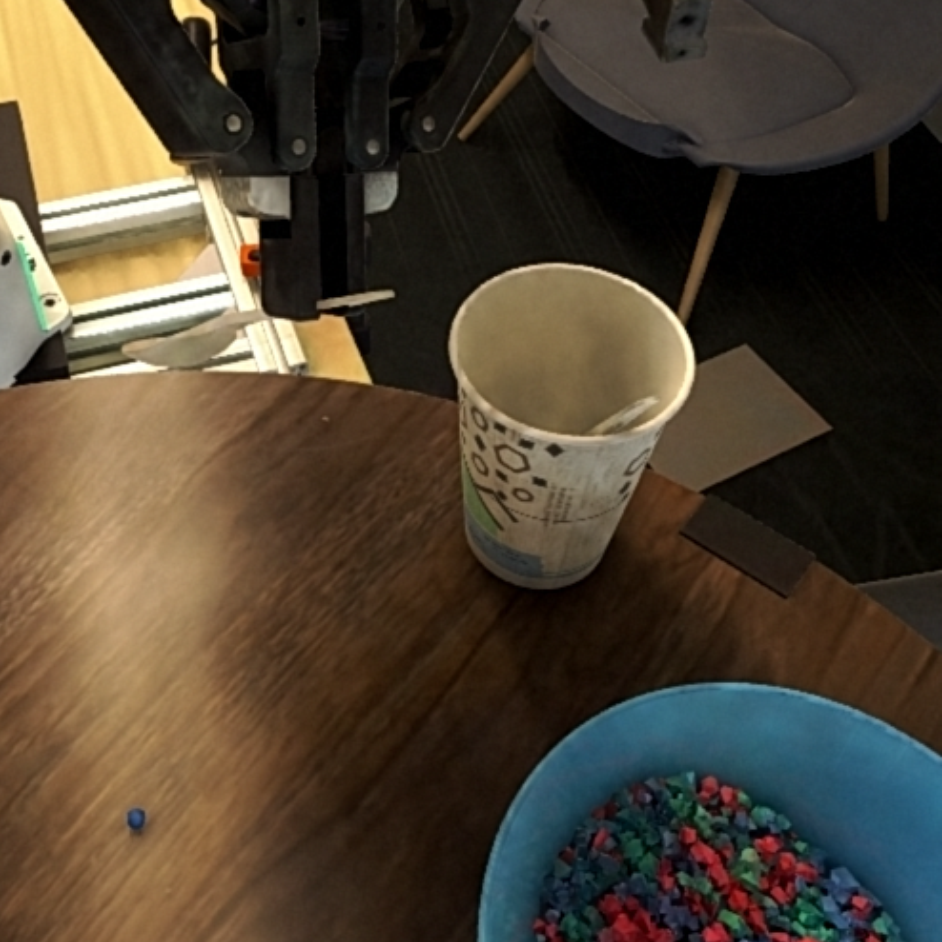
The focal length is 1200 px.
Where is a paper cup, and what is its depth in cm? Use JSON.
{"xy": [546, 359], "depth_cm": 49.3}
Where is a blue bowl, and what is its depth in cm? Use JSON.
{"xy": [822, 775], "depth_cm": 39.8}
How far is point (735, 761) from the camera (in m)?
0.404
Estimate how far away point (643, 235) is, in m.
2.202
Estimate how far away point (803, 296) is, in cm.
209.0
